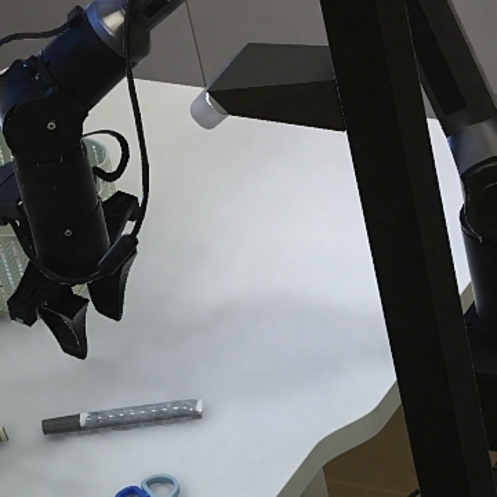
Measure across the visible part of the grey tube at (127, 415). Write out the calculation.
Real span ~ 9.9 cm
Opposite edges: (80, 422), (202, 406)
Apparent span = sqrt((202 - 80)**2 + (422 - 406)**2) = 123 px
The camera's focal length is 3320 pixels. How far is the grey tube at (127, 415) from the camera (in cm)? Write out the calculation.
Depth = focal length * real span / apparent span = 3320 * 9.9 / 123 = 267.2 cm
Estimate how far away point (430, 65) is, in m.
2.452
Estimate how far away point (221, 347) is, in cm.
271.4
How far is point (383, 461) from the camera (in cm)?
377.3
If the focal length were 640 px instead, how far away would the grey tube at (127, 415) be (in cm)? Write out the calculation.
Depth = focal length * real span / apparent span = 640 * 9.9 / 123 = 51.5 cm
